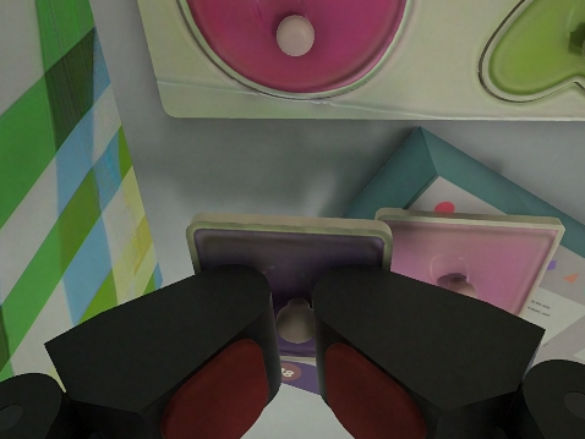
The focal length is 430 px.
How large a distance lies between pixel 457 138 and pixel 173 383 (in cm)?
15.0

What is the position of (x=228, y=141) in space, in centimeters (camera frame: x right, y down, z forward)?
(-2.9, -3.5, 19.4)

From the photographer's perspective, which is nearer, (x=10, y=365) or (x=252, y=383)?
(x=252, y=383)

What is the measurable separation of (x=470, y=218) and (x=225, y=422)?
11.2 cm

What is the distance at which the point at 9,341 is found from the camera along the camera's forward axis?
260 mm

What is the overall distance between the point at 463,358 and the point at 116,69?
162 mm

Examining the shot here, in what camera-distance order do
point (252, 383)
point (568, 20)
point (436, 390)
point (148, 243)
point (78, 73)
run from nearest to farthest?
point (436, 390) → point (252, 383) → point (568, 20) → point (78, 73) → point (148, 243)

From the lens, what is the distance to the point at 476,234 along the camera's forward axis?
0.551ft

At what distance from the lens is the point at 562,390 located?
0.289 ft

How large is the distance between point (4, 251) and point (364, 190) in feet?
0.58

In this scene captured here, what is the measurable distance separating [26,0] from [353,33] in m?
0.13

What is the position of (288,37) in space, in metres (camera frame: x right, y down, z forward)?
(-0.001, -0.061, 0.142)

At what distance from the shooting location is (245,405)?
0.12 m

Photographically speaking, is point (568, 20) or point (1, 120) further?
point (1, 120)

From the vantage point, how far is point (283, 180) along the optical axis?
0.21 meters

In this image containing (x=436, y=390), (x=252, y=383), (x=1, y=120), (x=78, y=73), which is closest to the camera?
(x=436, y=390)

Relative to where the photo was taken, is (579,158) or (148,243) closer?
(579,158)

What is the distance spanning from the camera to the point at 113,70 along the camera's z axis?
175mm

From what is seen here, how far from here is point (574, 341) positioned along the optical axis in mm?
218

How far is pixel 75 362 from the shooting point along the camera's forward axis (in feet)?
0.35

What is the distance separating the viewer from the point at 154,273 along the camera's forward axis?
0.52 m

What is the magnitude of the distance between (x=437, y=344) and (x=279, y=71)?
0.11m

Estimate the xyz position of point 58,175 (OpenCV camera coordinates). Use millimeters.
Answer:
(-135, -26, 255)
